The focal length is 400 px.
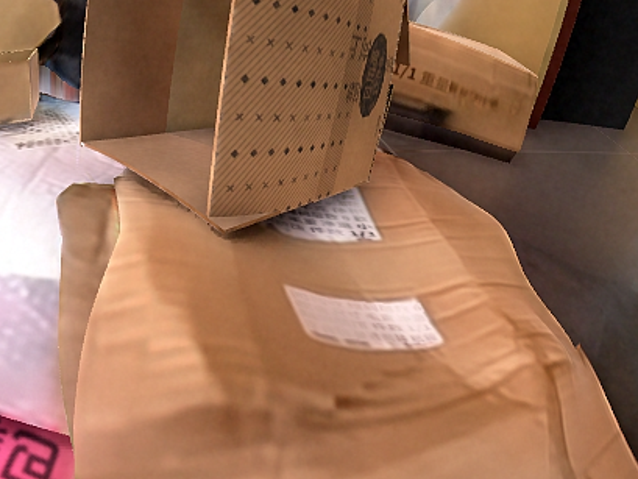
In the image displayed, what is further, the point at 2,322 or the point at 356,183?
the point at 356,183

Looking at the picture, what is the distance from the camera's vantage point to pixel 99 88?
191 mm

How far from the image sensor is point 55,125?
27.1cm

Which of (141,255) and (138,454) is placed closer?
(138,454)

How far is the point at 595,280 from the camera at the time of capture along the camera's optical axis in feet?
0.938

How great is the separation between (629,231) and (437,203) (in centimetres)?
30.0

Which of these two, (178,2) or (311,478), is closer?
(311,478)

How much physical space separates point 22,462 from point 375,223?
8.61 inches

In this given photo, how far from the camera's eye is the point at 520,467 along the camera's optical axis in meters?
0.119

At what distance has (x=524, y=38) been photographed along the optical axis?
43.5 centimetres

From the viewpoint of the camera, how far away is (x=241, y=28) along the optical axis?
0.402ft

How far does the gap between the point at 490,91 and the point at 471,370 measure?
326mm

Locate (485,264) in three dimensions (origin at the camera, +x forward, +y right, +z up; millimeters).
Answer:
(218, 97, -16)

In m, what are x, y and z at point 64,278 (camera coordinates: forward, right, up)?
(0.130, -0.097, -0.018)

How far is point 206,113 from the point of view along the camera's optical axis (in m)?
0.271

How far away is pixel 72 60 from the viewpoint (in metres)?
0.303

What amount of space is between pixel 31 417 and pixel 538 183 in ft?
1.544
